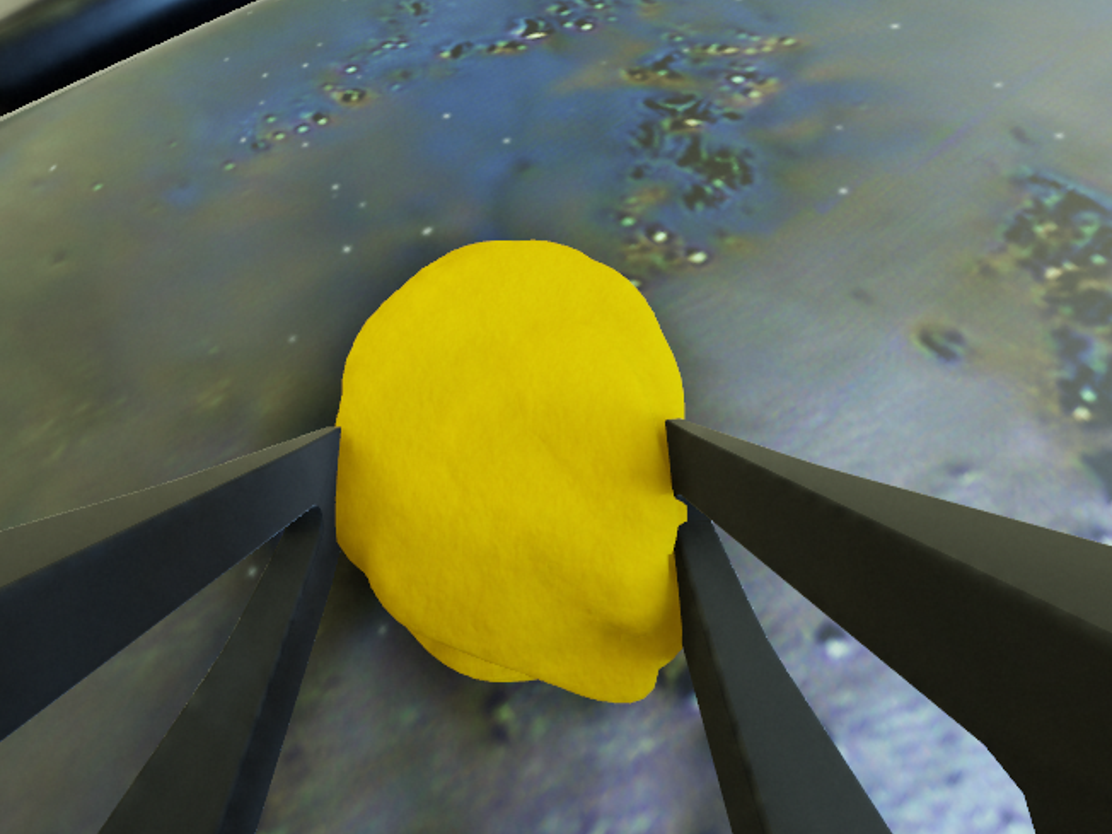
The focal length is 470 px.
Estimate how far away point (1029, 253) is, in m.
0.112
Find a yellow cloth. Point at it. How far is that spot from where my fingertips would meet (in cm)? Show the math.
Where the fingertips would meet: at (496, 454), depth ≈ 8.5 cm
Yellow cloth: at (524, 464), depth ≈ 7.1 cm
Forward = object depth - fingertip depth = 7.1 - 8.5 = -1.4 cm
Right of the fingertips ≈ 0.5 cm
Down from the fingertips ≈ 0.0 cm
Total distance = √(forward² + right² + down²) = √((-1.4)² + 0.5² + 0.0²) = 1.5 cm
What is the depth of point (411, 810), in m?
0.078
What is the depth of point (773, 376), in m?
0.104
